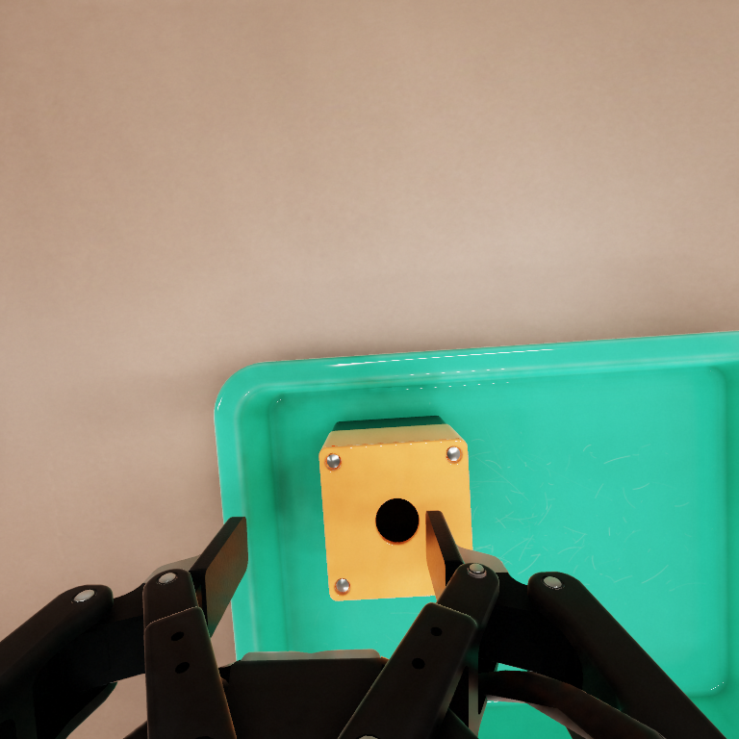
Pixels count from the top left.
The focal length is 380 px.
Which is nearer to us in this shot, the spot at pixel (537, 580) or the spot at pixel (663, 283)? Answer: spot at pixel (537, 580)
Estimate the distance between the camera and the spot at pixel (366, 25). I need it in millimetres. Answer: 231
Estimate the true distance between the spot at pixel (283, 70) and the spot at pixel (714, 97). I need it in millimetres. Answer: 266
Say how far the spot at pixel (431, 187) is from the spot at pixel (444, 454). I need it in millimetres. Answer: 166
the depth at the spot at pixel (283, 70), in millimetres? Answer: 234
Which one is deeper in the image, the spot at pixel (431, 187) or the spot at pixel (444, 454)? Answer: spot at pixel (431, 187)
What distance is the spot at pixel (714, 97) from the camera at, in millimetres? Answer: 231
